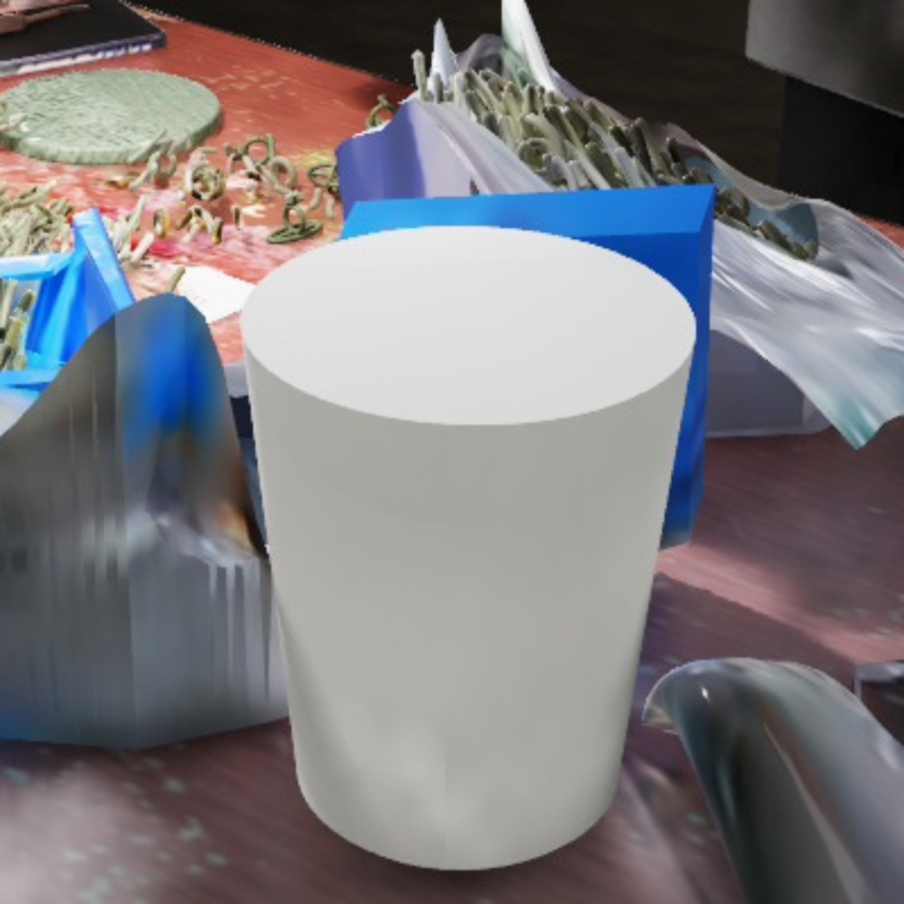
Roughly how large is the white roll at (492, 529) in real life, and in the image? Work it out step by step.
Real span ≈ 17.4 cm
Endpoints: (455, 226), (534, 858)
Span in pixels = √((534 - 455)² + (858 - 226)²) = 637 px
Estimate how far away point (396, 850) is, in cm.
60.0
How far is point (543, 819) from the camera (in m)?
0.597
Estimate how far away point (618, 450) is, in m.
0.539
